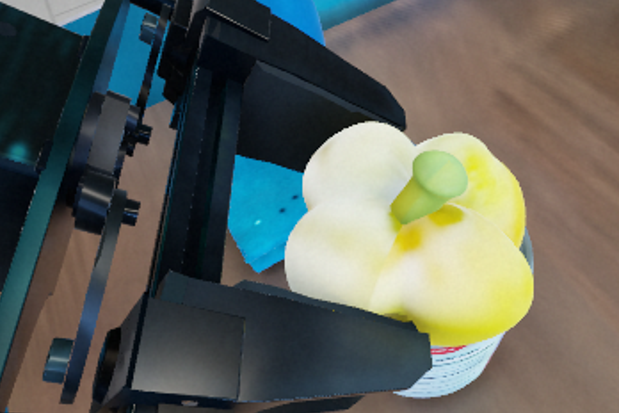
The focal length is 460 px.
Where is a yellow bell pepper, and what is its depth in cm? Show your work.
Pixel: (399, 212)
Endpoints: (306, 204), (524, 257)
Span in the image = √((524 - 306)² + (257 - 204)²) = 224 px
Physical span ≈ 4.2 cm
Depth = focal length × physical span / span in the image = 460 × 4.2 / 224 = 8.6 cm
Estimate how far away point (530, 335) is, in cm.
18.3
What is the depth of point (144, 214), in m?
0.243
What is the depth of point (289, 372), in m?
0.065
